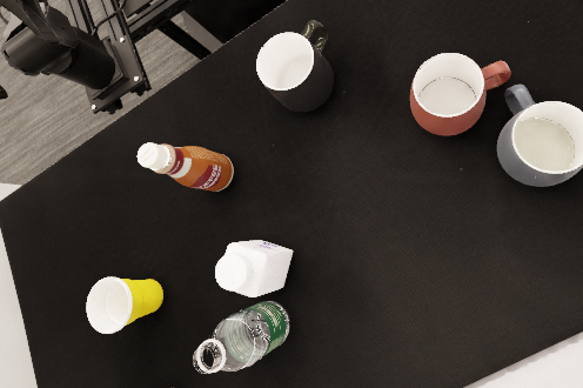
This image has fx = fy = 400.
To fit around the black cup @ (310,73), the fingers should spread 9 centimeters.
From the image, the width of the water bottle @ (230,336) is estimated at 6 centimeters.
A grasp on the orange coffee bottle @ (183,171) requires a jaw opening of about 5 centimeters.
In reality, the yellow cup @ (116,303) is 7 centimeters wide.
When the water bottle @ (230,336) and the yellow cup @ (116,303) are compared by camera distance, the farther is the yellow cup.
